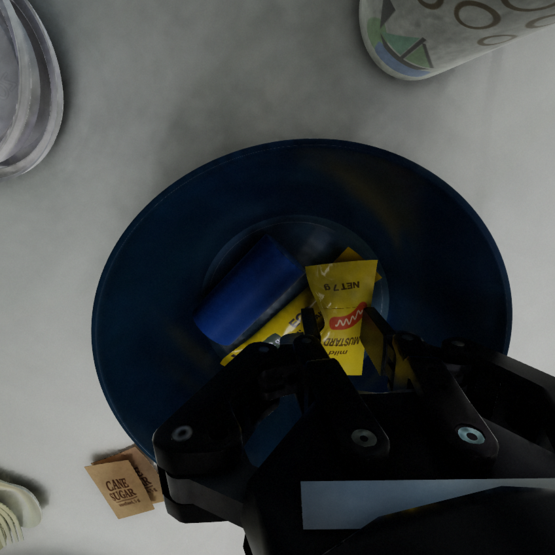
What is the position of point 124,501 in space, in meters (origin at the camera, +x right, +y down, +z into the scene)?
(-0.118, 0.173, 0.220)

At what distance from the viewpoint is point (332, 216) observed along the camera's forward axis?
159 millimetres

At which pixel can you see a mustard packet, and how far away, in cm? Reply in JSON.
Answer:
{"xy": [338, 340], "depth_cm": 16.8}

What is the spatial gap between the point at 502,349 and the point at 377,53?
0.145 meters

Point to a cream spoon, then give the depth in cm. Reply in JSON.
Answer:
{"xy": [25, 501], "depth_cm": 22.7}

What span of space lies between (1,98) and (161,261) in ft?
0.321

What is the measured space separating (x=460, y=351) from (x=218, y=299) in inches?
4.40

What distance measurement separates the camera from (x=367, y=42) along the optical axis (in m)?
0.143

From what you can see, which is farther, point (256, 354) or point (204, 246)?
point (204, 246)

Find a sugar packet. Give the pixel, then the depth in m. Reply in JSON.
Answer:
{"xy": [111, 483], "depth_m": 0.214}

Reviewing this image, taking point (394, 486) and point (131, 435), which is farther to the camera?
point (131, 435)

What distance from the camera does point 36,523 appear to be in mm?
223

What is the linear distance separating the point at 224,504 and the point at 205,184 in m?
0.097

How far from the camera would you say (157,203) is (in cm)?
10.2

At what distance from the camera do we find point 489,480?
0.059 meters

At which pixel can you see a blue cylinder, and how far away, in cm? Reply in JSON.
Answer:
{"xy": [245, 306], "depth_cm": 15.1}

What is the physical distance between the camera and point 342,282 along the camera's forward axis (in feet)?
0.516

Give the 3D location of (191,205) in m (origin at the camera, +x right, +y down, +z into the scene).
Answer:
(-0.033, -0.028, 0.114)

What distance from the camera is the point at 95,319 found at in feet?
0.372

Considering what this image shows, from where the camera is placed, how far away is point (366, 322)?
0.157 meters
